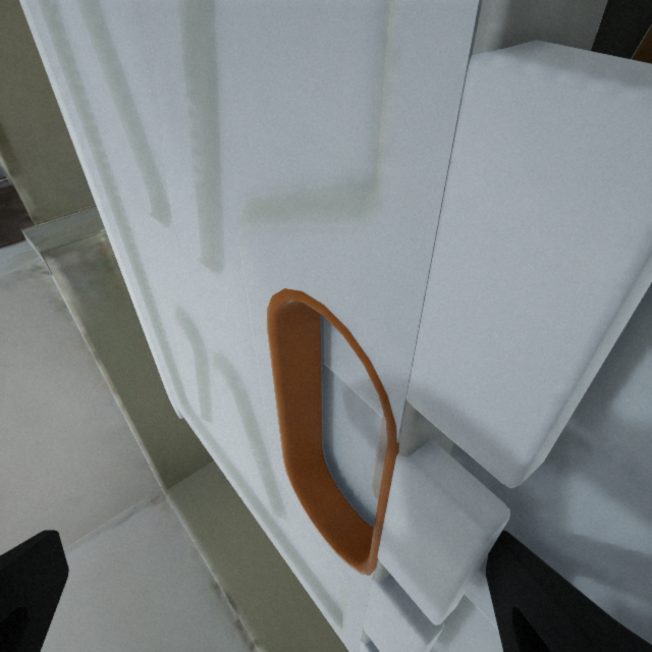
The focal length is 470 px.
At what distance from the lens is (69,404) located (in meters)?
0.436

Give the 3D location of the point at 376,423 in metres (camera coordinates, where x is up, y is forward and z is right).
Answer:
(-0.028, 0.135, 0.015)

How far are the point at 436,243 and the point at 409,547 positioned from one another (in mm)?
81

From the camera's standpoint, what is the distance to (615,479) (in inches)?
3.14

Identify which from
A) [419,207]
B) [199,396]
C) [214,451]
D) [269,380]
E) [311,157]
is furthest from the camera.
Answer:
[214,451]

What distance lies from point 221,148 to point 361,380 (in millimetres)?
69

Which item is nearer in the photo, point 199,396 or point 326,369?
point 326,369

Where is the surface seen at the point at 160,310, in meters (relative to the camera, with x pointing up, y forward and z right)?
(0.008, 0.242, -0.086)

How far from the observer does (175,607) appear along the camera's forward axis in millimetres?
437

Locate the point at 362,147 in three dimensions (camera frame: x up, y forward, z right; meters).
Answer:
(0.026, 0.069, 0.005)

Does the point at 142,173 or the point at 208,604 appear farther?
the point at 208,604

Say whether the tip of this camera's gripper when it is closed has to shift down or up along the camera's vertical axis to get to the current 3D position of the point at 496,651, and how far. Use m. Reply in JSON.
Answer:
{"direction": "down", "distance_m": 0.049}

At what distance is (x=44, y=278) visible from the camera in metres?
0.377

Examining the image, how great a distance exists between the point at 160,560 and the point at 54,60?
460mm

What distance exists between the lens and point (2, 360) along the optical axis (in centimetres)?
38.3

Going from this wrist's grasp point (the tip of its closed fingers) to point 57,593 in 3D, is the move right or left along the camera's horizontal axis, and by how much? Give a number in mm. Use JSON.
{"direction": "left", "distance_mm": 49}

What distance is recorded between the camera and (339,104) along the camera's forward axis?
0.225 ft

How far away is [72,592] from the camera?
46.0 cm

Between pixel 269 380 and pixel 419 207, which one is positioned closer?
pixel 419 207

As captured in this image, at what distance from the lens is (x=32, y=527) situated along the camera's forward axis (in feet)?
1.528

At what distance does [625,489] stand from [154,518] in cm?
53.5

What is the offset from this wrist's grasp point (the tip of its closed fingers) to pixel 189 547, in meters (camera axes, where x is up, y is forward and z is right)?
(-0.178, 0.376, -0.130)

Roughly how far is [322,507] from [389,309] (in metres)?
0.118

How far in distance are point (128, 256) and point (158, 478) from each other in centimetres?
37.4

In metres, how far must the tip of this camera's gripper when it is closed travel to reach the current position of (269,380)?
0.047

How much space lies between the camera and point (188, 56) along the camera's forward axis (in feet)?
0.301

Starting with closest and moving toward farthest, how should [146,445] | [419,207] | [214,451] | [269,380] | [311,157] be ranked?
[419,207], [311,157], [269,380], [214,451], [146,445]
